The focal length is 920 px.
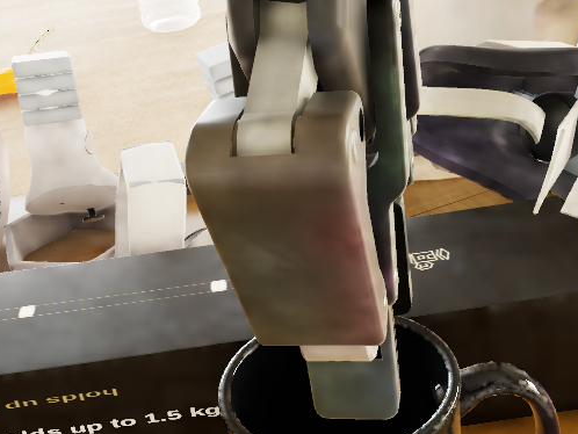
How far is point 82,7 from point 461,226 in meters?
0.77

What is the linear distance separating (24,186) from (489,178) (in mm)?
351

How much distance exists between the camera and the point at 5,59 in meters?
0.96

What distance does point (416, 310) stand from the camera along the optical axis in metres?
0.38

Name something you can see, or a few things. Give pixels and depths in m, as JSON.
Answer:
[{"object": "vr headset", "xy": [557, 107], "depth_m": 0.553}]

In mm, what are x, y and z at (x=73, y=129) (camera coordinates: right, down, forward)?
(-128, -51, 557)

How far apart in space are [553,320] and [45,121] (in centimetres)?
31.4

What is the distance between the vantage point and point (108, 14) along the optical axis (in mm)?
1055

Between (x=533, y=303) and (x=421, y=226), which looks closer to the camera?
(x=533, y=303)

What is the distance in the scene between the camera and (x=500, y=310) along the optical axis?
38.1 centimetres

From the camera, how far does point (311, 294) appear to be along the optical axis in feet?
0.56

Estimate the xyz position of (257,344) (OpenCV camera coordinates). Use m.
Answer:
(-0.012, 0.046, 0.331)

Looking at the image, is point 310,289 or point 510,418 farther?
point 510,418

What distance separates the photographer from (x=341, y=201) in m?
0.15

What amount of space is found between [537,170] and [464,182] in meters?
0.07

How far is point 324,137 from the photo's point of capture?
0.14 meters

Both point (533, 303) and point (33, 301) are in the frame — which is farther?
point (33, 301)

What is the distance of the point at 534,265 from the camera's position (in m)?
0.40
